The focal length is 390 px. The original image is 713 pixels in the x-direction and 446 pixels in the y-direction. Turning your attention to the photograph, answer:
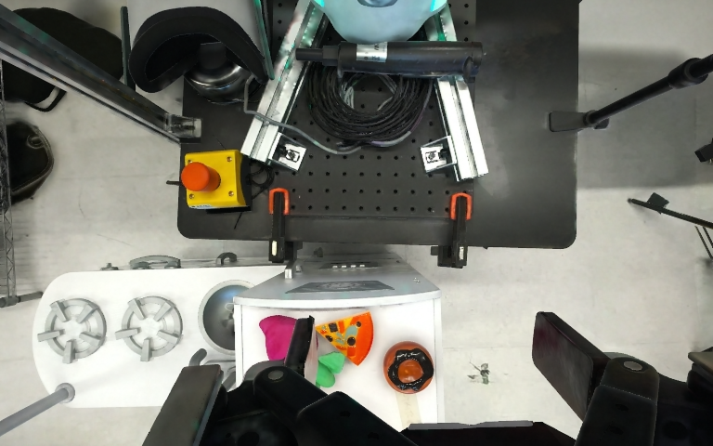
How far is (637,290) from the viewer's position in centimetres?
128.4

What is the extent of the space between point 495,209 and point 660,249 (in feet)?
3.441

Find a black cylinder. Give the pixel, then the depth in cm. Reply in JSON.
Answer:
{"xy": [423, 55], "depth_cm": 51.2}

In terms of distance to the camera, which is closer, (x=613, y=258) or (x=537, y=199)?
(x=537, y=199)

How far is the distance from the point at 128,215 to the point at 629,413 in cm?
149.2

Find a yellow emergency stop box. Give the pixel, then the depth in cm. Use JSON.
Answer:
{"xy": [227, 190], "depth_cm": 53.9}

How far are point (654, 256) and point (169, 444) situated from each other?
1.574 meters

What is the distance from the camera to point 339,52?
1.721 ft

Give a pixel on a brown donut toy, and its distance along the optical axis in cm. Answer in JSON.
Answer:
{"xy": [415, 374], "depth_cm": 46.0}

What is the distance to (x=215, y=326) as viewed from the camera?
890 millimetres

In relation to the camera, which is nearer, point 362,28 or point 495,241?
point 362,28

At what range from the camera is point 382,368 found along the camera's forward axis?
0.471 metres

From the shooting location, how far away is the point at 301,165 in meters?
0.588

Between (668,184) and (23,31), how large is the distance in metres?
1.613

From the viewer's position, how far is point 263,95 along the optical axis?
1.805ft

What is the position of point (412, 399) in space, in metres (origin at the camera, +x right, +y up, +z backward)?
(0.069, -0.215, -0.483)

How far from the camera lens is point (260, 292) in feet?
1.666

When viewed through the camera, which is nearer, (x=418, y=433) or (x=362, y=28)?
(x=418, y=433)

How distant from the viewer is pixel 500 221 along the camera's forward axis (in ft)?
1.945

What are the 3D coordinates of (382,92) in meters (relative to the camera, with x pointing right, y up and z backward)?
(0.039, 0.194, -0.587)

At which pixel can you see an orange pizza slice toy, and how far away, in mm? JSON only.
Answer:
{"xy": [353, 334], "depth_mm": 469}

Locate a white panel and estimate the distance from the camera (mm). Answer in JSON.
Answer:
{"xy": [404, 281], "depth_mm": 566}
